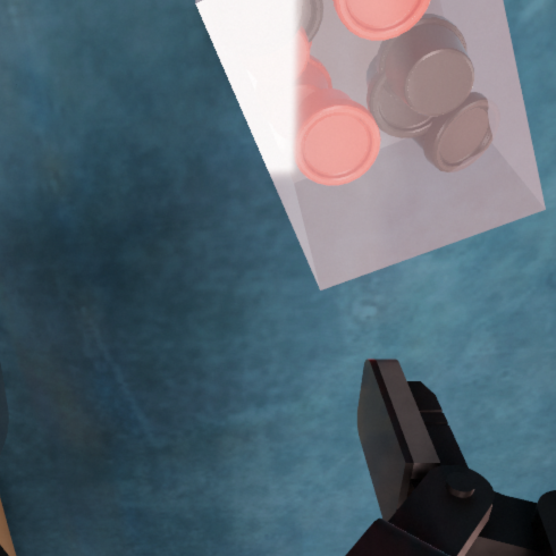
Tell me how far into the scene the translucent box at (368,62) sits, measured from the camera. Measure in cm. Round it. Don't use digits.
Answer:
Twenty-two centimetres.
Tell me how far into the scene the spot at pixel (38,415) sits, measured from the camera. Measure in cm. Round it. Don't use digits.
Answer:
Forty-two centimetres.
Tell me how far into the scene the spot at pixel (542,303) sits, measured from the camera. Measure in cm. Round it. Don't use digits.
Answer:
Thirty-seven centimetres.
